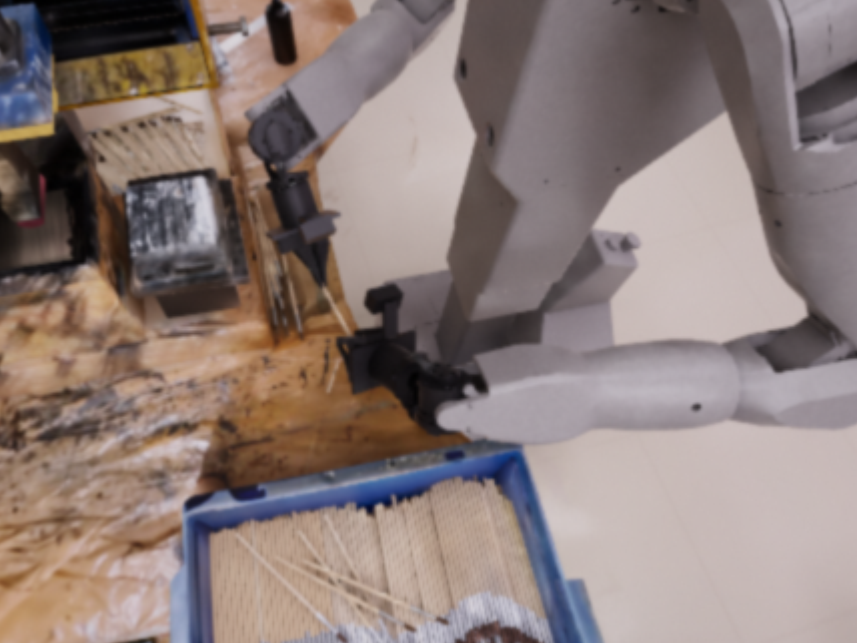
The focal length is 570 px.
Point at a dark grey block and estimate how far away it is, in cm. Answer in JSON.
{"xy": [167, 227], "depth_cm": 73.7}
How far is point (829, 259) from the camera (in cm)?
51.6
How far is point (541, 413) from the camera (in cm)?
62.7
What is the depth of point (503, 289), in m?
1.044
